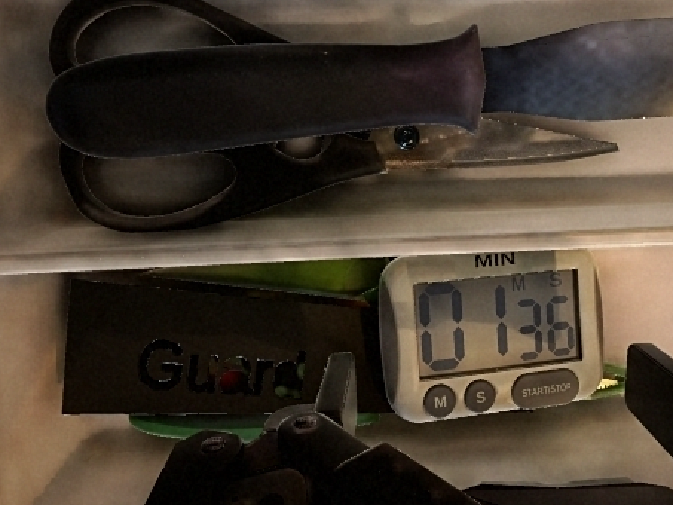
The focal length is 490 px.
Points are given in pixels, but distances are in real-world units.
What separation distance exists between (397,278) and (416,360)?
3.0 centimetres

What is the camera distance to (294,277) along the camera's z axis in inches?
7.45

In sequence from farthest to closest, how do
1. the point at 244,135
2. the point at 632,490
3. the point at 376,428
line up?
1. the point at 376,428
2. the point at 244,135
3. the point at 632,490

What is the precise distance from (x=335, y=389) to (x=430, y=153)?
0.308 ft

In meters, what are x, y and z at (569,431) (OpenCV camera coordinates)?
(0.100, 0.076, 0.200)

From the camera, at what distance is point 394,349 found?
17.3cm

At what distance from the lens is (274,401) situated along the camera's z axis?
7.30 inches

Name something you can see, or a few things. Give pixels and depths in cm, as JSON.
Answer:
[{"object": "knife", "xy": [332, 82], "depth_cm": 14.5}, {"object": "scissors", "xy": [502, 141], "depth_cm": 17.6}]

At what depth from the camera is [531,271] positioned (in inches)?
6.86

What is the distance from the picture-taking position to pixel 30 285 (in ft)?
0.616

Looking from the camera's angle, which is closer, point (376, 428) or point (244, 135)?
point (244, 135)

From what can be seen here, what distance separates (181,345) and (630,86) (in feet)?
0.567

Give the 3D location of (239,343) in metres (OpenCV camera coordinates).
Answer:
(-0.034, 0.034, 0.187)

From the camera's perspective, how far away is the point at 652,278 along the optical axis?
0.620 feet

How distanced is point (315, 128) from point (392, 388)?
0.093 metres

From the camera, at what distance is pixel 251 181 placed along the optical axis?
0.179m

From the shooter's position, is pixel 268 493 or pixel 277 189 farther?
pixel 277 189

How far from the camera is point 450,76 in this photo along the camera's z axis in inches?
5.53
